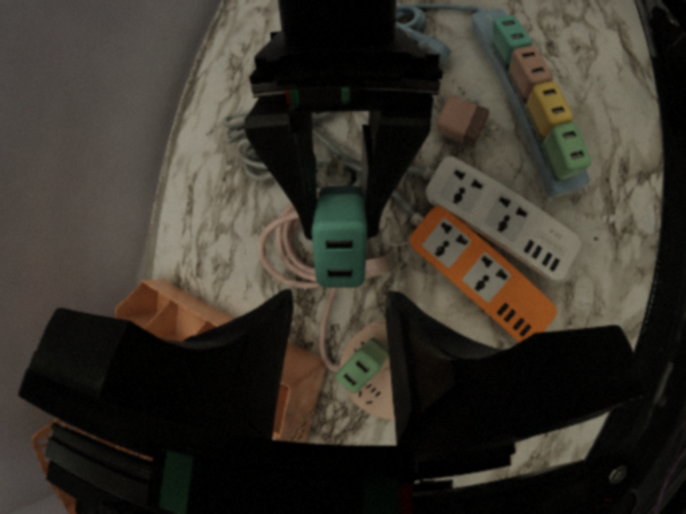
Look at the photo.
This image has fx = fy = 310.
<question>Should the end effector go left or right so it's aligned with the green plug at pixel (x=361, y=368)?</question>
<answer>I'd say right.</answer>
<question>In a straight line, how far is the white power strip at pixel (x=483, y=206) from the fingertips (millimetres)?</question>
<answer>The fingertips are 187 millimetres from the white power strip at pixel (x=483, y=206).</answer>
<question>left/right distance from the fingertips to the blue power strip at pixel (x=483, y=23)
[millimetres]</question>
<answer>Best guess: 151 millimetres to the right.</answer>
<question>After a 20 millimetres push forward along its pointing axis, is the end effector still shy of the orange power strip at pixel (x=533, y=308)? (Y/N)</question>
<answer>Y.</answer>
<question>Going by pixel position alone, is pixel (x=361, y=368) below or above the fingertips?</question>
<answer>Pixel (x=361, y=368) appears below the fingertips in the photo.</answer>
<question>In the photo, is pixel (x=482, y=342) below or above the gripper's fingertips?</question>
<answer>In the photo, pixel (x=482, y=342) is below the gripper's fingertips.</answer>
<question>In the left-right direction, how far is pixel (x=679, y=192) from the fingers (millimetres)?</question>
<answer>Estimate: 387 millimetres to the right.</answer>
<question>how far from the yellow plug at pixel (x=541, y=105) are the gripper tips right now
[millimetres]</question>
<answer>My estimate: 231 millimetres.</answer>
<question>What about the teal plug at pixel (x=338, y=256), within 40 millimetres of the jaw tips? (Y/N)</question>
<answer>Y.</answer>
